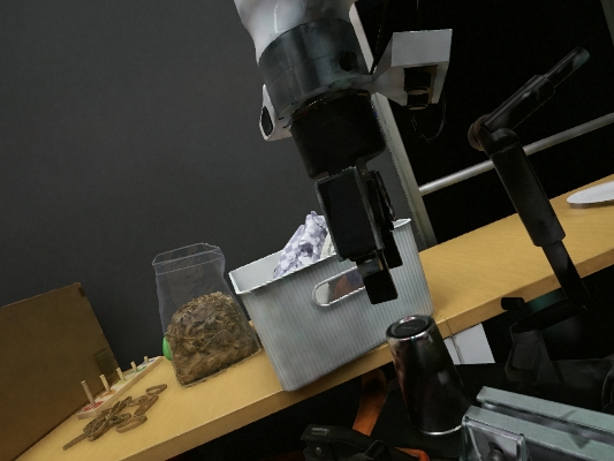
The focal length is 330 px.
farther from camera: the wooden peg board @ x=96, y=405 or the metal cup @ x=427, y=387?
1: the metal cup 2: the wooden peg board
2

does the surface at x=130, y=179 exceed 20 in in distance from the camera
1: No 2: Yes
2

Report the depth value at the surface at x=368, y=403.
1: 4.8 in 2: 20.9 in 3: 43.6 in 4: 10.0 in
2

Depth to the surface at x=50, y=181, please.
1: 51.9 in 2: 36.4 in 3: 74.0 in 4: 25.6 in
2

